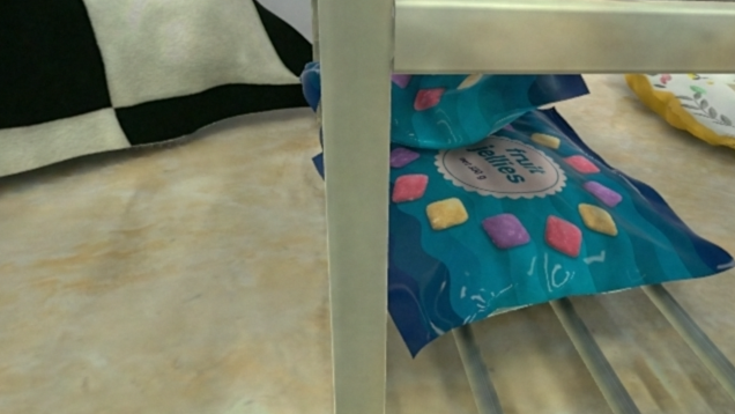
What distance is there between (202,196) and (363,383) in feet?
1.07

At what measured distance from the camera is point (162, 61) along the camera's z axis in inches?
20.16

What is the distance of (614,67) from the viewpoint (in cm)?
11.3

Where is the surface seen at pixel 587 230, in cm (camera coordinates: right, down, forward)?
(11.6, 1.3, 28.1)

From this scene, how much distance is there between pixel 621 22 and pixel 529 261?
171 millimetres

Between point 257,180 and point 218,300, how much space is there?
151 millimetres

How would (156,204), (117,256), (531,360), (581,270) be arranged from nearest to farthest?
(581,270) < (531,360) < (117,256) < (156,204)

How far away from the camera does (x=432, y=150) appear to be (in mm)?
348

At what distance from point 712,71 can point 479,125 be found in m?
0.21

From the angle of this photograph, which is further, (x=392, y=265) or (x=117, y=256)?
(x=117, y=256)

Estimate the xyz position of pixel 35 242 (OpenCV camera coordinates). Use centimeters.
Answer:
(-21.1, 2.2, 39.8)

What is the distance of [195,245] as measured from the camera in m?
0.39

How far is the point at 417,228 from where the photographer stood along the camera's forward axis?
0.29 m

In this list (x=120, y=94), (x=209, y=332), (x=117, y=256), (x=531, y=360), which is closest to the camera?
(x=531, y=360)

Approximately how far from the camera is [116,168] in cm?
49.3

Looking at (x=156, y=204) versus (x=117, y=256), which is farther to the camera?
(x=156, y=204)

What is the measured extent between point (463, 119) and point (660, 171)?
0.26 meters

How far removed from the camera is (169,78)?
520 millimetres

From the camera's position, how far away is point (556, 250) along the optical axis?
0.889 ft

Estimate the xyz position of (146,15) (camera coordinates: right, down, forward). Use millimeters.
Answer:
(-183, -162, 500)

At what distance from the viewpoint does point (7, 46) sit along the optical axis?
1.441ft

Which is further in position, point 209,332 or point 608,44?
point 209,332

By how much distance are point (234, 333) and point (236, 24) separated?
345 millimetres
